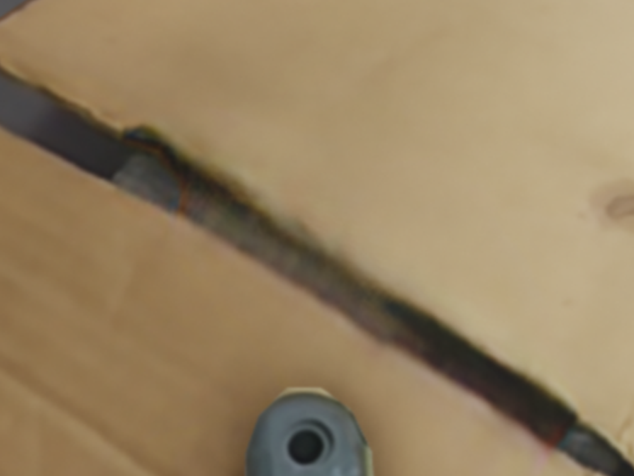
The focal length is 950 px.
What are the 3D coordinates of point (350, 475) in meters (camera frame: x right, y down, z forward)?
(0.007, 0.049, 0.193)

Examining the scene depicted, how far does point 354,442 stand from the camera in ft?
0.65

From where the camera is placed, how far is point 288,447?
0.645 ft

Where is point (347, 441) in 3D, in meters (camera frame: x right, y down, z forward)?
(0.006, 0.043, 0.197)

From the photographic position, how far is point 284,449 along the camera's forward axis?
0.20 m

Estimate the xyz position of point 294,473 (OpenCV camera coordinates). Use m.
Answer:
(-0.005, 0.049, 0.194)

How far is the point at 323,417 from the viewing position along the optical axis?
0.655 ft

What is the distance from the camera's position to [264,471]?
7.64 inches

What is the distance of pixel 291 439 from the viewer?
197mm

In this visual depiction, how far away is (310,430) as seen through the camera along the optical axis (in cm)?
19.8

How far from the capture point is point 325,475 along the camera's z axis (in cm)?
19.3

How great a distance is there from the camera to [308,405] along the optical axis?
201mm
